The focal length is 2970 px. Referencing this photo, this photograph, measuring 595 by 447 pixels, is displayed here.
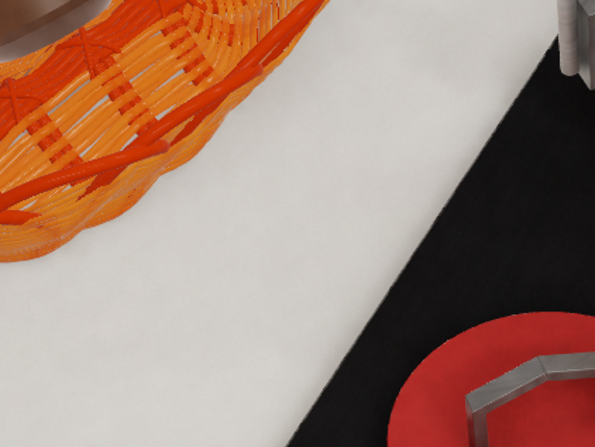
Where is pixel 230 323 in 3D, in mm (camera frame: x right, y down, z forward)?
(-15, 22, 661)

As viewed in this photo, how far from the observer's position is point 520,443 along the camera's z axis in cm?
61.4

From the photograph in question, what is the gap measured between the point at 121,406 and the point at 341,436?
0.05m

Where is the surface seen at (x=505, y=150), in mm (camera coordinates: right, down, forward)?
(47, -17, 678)

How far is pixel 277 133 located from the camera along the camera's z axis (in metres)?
0.70

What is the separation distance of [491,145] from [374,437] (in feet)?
0.28

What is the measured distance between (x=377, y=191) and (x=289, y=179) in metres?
0.02

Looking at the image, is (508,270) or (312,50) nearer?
(508,270)

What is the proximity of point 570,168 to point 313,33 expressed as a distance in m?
0.08

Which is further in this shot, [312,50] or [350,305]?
[312,50]

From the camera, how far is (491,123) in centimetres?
69.4

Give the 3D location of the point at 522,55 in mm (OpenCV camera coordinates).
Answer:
(54, -40, 708)

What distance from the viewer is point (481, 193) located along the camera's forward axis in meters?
0.67

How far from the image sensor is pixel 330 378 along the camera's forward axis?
639mm

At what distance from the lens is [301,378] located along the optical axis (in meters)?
0.65

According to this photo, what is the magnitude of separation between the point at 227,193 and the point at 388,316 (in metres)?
0.06

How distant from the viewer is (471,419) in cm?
60.2

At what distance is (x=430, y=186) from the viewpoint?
683 mm

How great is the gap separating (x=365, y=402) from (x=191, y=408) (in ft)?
0.13

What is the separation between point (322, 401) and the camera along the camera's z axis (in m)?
0.64
